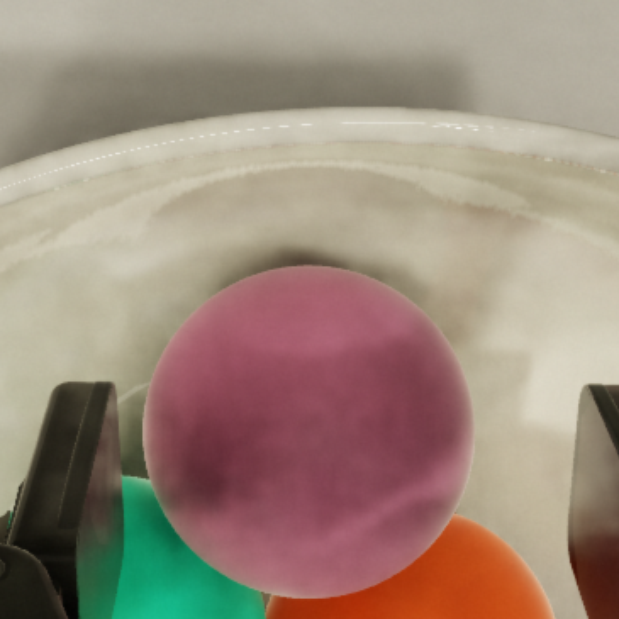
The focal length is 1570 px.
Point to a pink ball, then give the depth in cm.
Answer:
(251, 436), 16.9 cm

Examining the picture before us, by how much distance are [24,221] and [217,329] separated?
2.5cm

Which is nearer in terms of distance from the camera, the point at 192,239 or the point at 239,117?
the point at 239,117

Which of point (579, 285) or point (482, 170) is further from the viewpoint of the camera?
point (579, 285)

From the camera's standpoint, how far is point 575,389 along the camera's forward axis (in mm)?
208

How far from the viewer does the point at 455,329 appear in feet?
0.672

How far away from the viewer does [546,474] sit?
0.711 feet

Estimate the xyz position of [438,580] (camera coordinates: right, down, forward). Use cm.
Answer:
(1.6, 3.3, 19.3)

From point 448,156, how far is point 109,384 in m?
0.044

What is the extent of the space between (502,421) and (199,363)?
0.181 feet

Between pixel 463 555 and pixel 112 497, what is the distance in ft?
0.168

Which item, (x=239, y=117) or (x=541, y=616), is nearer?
(x=239, y=117)

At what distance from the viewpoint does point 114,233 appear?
183 mm

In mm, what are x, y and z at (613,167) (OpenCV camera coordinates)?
(25, -12, 132)

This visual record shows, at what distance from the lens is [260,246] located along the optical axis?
0.632ft

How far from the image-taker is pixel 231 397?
17.1 cm

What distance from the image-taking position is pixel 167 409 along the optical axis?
0.177 metres

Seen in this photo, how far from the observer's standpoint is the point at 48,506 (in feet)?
0.470
